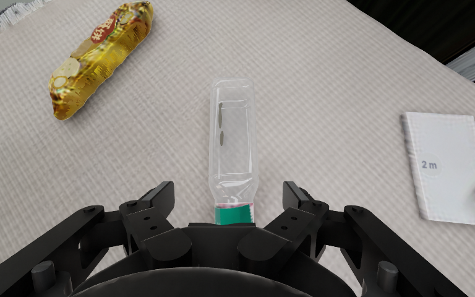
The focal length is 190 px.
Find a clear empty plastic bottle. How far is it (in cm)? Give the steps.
Location: (232, 134)
Opposite edges: (209, 150), (257, 150)
Apparent span = 257 - 209 = 48 px
True span ≈ 5.3 cm
Depth = focal length * true span / apparent span = 190 * 5.3 / 48 = 21.0 cm
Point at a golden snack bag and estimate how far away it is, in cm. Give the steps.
Location: (132, 21)
Opposite edges: (52, 105), (149, 2)
Apparent span = sqrt((149 - 52)^2 + (105 - 2)^2) = 141 px
True span ≈ 20.9 cm
Depth = focal length * true span / apparent span = 190 * 20.9 / 141 = 28.2 cm
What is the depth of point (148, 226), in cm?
7.3
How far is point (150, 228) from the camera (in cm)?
7.2
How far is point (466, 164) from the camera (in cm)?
24.4
